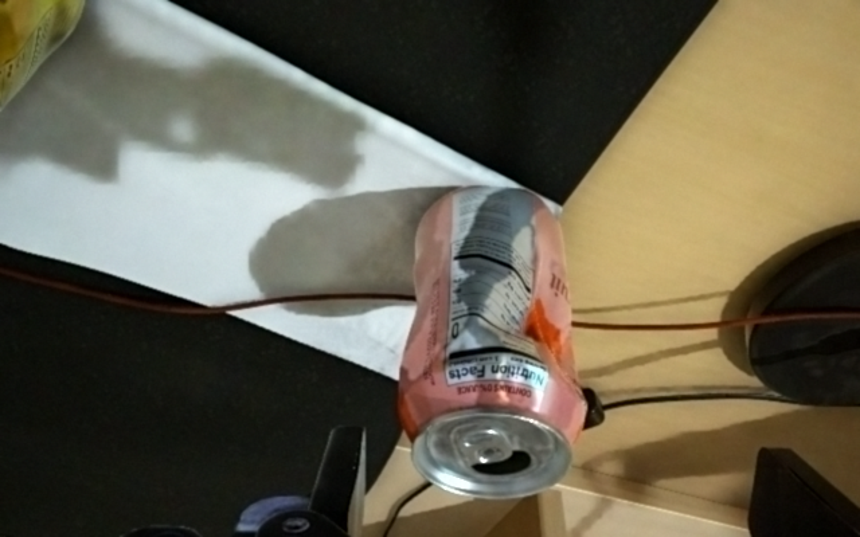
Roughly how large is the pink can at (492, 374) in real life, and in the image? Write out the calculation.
True size ~ 12.1 cm
Opposite edges: (492, 186), (492, 499)
Apparent size = 499 - 186 = 313 px
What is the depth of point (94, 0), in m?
0.245
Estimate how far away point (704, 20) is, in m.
0.255
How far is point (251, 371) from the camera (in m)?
0.384
